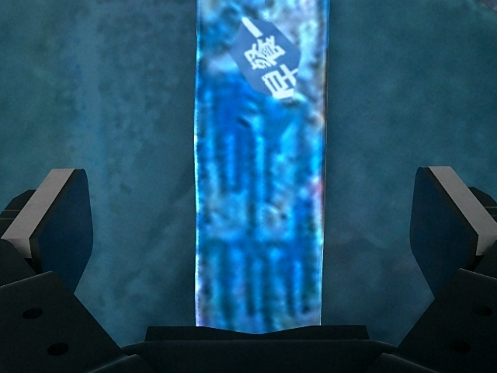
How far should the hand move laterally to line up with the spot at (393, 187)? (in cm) 6.5 right
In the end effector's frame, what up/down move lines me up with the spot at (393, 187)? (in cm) 5.0 down
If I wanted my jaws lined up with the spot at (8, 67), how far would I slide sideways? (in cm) 10.6 left
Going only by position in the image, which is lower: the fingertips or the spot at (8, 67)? the fingertips
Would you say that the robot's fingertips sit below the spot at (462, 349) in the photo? no
